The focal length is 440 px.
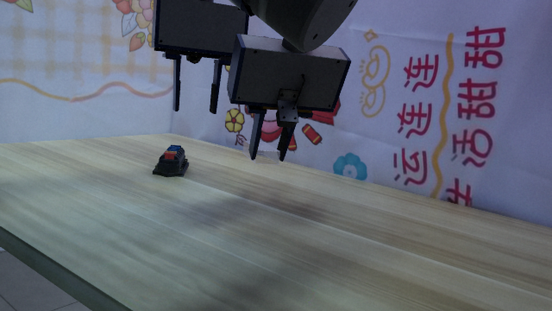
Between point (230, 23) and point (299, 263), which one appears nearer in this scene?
point (299, 263)

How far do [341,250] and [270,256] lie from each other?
3.52 inches

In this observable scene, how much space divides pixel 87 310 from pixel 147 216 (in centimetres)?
130.8

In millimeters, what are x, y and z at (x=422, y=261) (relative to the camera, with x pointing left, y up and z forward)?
(-167, -121, 503)

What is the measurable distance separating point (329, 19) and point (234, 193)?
0.467m

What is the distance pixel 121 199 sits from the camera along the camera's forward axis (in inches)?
23.70

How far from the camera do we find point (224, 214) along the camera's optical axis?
1.930ft

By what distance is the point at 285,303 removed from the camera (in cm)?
37.9

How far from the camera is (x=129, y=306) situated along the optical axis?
0.349 metres

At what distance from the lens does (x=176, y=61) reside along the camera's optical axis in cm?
73.2

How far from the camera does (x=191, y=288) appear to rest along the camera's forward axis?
38.8 centimetres

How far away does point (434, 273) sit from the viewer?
0.474 metres

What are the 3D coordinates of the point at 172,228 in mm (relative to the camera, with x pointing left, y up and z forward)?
(122, -86, 520)

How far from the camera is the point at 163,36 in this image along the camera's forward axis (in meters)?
0.708

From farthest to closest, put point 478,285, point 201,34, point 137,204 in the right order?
point 201,34 > point 137,204 > point 478,285

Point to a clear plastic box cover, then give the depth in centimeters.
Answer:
(265,152), 68.1 centimeters

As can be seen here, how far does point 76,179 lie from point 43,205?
129 millimetres

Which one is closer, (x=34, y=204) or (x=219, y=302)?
(x=219, y=302)
